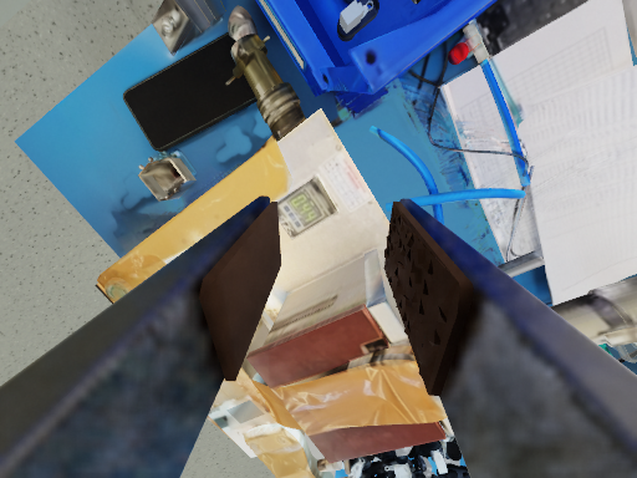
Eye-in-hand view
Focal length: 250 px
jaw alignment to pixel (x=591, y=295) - 14 cm to the right and 5 cm down
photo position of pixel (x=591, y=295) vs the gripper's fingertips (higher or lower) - lower
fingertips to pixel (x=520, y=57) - 23 cm to the right, 12 cm up and 31 cm forward
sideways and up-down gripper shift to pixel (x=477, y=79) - 18 cm to the right and 9 cm up
